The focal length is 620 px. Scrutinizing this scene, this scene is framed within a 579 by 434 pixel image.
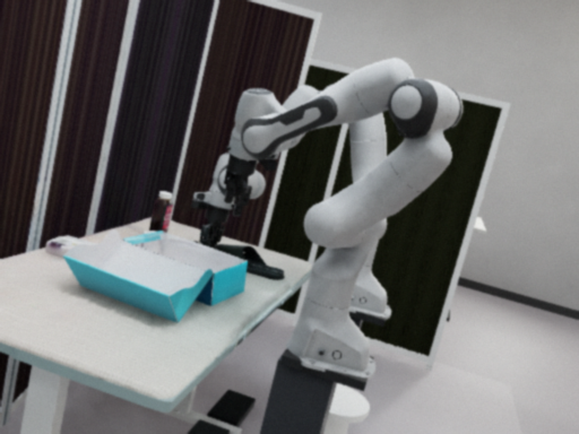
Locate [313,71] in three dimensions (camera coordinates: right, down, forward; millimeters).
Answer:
(140, -838, 3593)

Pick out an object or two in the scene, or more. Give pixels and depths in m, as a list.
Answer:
- flat black slab [235, 402]: 2.625 m
- dark bottle [162, 204]: 2.239 m
- open shoebox [179, 274]: 1.681 m

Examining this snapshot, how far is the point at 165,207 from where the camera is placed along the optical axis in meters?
2.239

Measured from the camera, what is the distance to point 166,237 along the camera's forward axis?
6.529 ft

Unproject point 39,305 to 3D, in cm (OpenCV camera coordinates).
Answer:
(-58.6, 20.8, 145.8)

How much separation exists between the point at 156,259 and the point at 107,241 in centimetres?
14.5

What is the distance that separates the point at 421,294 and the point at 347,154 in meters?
0.914

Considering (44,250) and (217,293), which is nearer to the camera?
(217,293)

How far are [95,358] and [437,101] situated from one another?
2.843 ft

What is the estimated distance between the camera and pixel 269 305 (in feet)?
6.159

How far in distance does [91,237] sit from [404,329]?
2.132 m

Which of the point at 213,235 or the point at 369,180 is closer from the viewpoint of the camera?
the point at 369,180

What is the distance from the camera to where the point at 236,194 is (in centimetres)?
165.7

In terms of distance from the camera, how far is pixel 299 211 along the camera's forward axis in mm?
3709

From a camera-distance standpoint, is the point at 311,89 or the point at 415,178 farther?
the point at 311,89

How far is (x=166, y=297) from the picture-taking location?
1473 mm

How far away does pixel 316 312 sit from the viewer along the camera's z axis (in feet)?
4.786

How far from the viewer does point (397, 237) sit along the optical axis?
3583mm
